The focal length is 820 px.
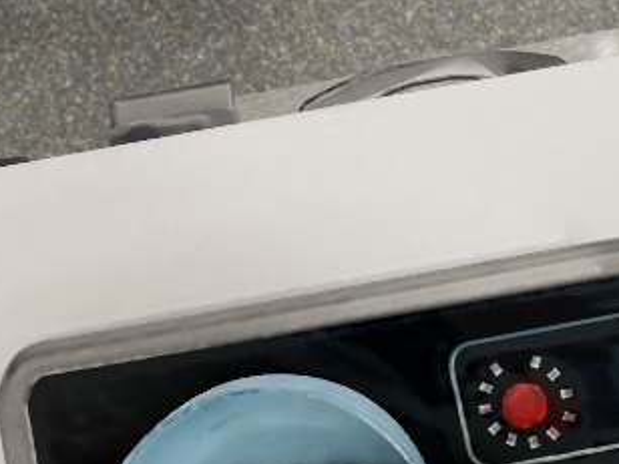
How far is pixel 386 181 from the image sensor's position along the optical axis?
0.21 m

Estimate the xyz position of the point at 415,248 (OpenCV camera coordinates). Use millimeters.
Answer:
(28, 4, 211)

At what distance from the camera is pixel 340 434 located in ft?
0.67

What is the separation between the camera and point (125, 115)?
0.27 m

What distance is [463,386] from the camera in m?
0.21

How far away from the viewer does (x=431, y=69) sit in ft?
1.15

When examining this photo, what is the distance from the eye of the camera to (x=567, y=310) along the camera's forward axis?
0.20 metres

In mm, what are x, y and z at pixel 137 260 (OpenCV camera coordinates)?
(-42, 7, 220)

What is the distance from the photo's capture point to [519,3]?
29.18 inches

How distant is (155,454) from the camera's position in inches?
7.89

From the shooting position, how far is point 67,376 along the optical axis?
220mm
